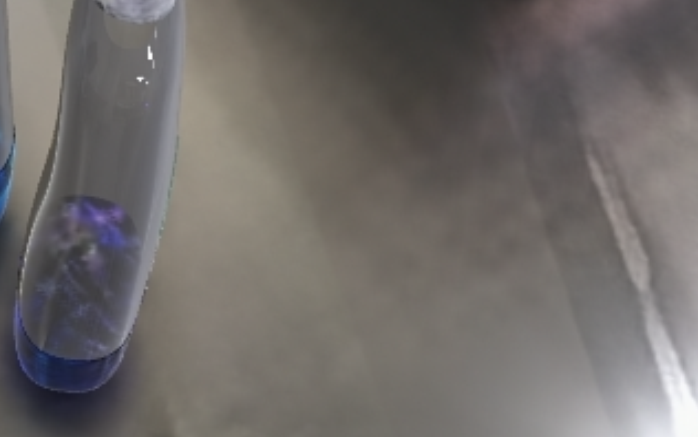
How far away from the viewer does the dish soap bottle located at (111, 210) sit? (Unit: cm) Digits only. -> 47.9
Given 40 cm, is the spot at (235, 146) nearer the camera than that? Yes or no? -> no
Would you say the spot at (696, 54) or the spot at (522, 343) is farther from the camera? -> spot at (696, 54)
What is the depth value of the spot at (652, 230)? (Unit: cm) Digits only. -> 77.4
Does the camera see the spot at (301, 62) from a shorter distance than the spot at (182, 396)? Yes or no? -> no
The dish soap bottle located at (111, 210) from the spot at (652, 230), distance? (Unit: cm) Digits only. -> 40.5
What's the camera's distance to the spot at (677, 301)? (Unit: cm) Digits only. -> 75.0
